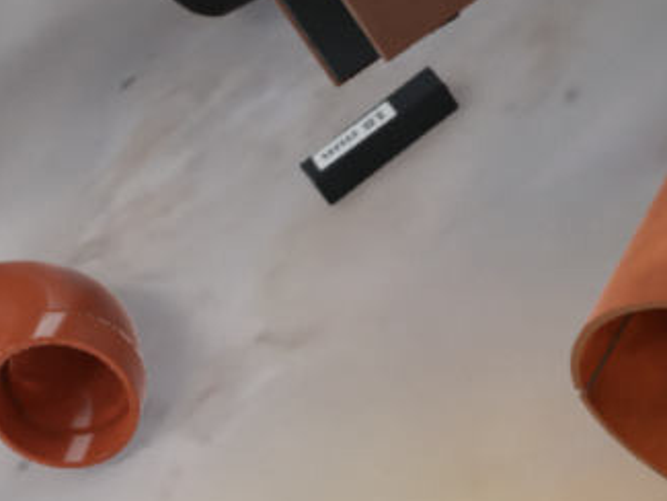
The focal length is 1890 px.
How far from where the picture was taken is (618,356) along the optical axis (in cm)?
62.2

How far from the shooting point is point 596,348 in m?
0.608

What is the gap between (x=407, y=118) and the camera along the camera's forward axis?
866 mm

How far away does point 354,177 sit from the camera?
869 mm

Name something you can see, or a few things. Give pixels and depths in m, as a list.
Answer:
- small black block [395,118]: 0.865 m
- orange pipe elbow [74,352]: 0.891 m

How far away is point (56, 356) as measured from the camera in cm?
89.6

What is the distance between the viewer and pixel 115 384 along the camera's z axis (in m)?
0.852

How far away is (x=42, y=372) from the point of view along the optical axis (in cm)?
89.1
